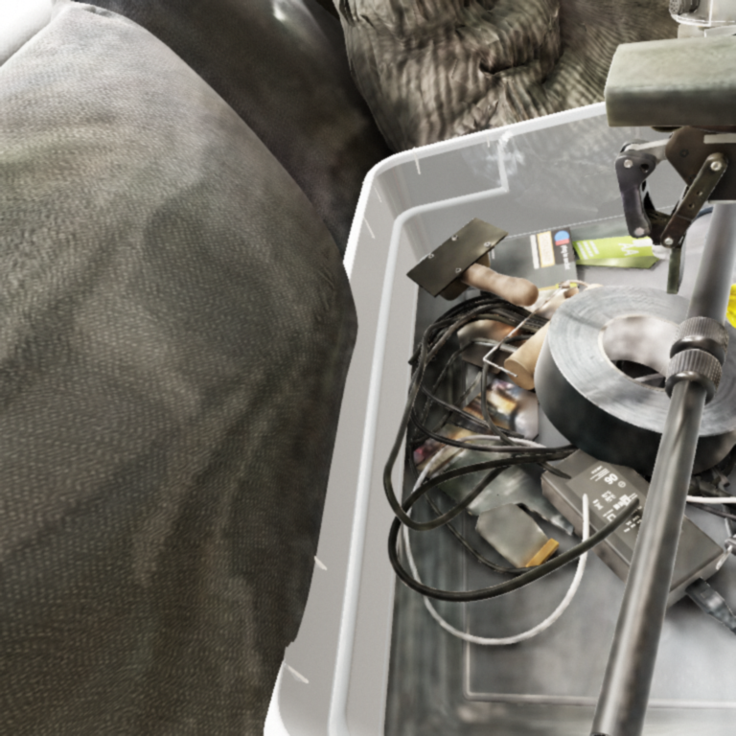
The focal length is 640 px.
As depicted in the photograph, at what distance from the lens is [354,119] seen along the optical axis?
71.9cm

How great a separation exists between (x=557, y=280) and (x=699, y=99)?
363mm

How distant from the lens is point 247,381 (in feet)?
1.074

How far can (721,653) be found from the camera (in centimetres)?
38.6

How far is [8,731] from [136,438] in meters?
0.117

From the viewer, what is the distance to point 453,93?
646mm

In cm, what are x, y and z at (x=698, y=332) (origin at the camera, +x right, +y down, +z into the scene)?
(21.4, -2.3, 41.8)

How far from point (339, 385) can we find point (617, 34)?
24.12 inches

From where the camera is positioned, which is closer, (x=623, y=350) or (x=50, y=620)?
(x=50, y=620)

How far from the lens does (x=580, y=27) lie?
74.2cm

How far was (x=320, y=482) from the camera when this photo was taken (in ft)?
1.271

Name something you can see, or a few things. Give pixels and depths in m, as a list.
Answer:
- tangled black cables (616, 499): 0.439 m

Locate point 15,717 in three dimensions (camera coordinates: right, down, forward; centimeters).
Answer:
(-13.0, 12.9, 23.8)

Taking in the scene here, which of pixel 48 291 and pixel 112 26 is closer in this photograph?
pixel 48 291

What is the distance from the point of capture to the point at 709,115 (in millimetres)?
294

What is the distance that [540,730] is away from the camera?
385 millimetres

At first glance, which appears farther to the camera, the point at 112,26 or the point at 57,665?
the point at 112,26

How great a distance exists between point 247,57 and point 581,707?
58.8cm
